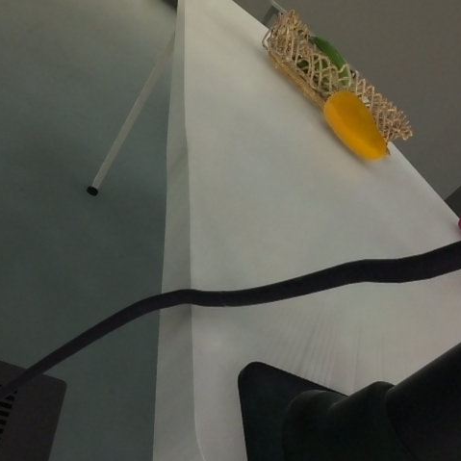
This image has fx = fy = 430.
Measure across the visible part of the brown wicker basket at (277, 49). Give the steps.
Real size ~ 7.4 cm
Edges: (315, 105), (349, 69)
Size in pixels = sqrt((349 - 315)**2 + (105 - 69)**2) = 50 px
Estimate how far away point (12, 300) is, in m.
1.04
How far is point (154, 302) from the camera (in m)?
0.15
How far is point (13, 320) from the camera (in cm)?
100.0
